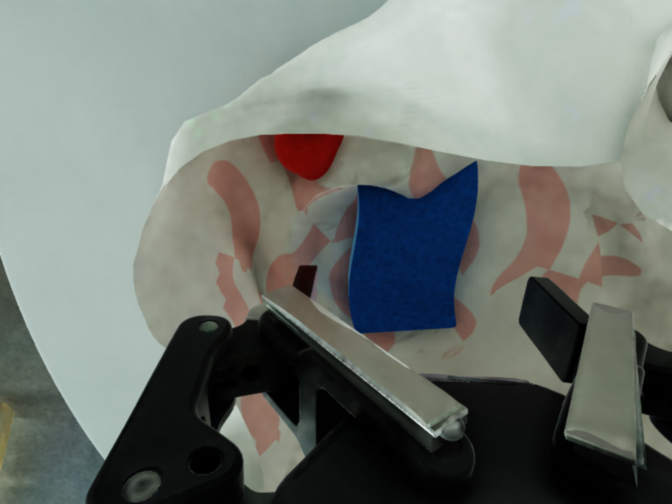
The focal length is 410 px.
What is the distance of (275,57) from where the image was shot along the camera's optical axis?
0.722 feet

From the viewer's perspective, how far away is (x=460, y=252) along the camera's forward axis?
22.9cm

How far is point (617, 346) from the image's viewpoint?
9.4cm

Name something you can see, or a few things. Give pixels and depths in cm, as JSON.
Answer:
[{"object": "blue sponge", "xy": [418, 237], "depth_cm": 22.6}]

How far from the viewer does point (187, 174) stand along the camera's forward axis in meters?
0.17

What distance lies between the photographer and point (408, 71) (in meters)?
0.13

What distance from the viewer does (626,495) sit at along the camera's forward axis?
71 mm

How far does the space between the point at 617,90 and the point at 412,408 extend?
9.8 cm

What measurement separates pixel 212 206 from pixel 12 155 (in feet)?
0.43

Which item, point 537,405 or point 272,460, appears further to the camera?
point 272,460

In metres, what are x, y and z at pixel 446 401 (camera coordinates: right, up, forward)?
(0.020, -0.027, 0.075)

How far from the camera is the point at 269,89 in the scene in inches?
6.22

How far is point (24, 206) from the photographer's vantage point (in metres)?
0.25

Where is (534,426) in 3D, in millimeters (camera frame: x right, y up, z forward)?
(41, -36, 85)

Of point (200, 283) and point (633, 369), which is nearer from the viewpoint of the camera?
point (633, 369)

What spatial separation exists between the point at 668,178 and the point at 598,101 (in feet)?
0.09

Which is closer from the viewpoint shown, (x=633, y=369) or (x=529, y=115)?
(x=633, y=369)

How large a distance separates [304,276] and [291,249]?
0.10 metres
